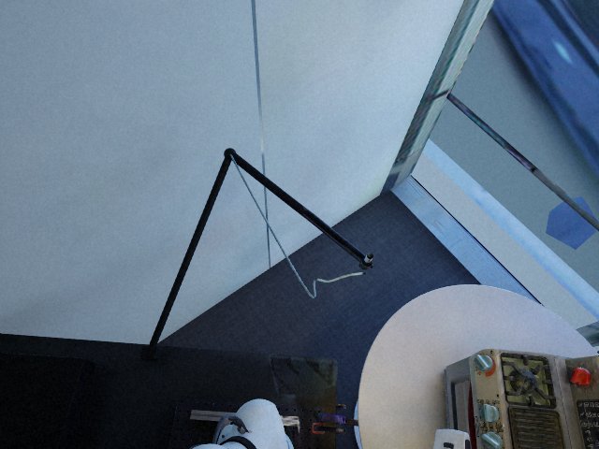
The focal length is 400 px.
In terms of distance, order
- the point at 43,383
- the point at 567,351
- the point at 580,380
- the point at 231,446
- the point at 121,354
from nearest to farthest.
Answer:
the point at 231,446 → the point at 580,380 → the point at 43,383 → the point at 121,354 → the point at 567,351

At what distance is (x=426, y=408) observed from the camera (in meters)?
1.295

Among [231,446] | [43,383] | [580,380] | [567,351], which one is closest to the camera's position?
[231,446]

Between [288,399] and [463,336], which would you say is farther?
[463,336]

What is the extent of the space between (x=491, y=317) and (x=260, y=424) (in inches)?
39.30

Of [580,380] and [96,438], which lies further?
[96,438]

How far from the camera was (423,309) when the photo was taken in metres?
1.447

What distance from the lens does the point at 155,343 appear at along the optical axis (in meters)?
1.269

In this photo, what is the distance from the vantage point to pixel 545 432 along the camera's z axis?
0.939 meters

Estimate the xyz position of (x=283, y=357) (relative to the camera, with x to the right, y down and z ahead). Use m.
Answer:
(-0.055, 0.447, 1.328)

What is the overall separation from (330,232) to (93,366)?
0.890m

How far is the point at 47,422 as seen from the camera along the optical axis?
113.3cm

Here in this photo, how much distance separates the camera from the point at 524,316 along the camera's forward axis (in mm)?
1450

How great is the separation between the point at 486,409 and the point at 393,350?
43.3cm

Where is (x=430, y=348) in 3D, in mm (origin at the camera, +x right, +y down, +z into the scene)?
(459, 433, 1384)

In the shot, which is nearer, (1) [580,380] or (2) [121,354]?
(1) [580,380]

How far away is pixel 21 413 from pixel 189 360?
477 mm

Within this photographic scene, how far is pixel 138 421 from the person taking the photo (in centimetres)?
122.2

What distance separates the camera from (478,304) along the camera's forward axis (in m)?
1.464

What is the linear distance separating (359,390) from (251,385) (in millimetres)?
358

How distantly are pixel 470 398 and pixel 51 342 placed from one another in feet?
4.310

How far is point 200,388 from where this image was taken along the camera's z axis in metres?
1.273

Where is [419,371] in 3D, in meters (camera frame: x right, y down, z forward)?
(0.409, 0.501, 1.346)
